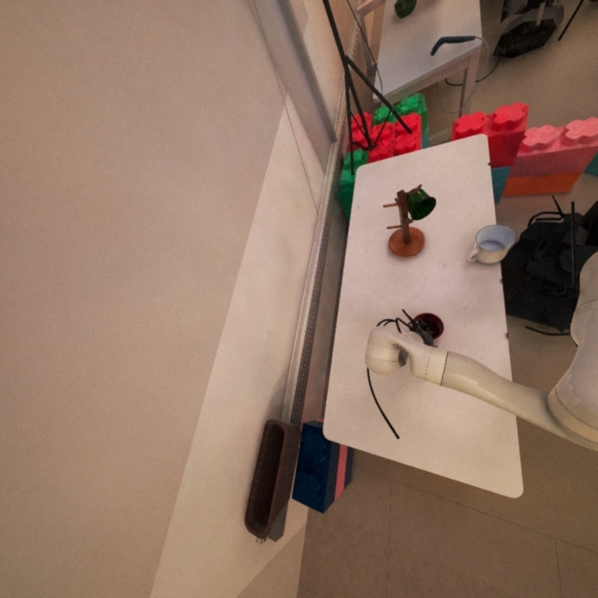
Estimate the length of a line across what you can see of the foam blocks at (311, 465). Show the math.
Actual span ≈ 19.3 cm
Endpoints: (296, 463), (337, 469)
Span in the image = √((337 − 296)² + (469 − 463)²) = 41 px
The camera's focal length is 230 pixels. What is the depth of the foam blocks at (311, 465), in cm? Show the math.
Depth = focal length × actual span ÷ span in the image = 230 × 19.3 ÷ 41 = 108.3 cm
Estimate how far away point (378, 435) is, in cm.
84.7
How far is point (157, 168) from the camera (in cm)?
56.6
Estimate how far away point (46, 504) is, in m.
0.405
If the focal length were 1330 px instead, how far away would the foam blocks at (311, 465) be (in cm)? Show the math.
Depth = focal length × actual span ÷ span in the image = 1330 × 19.3 ÷ 41 = 626.1 cm
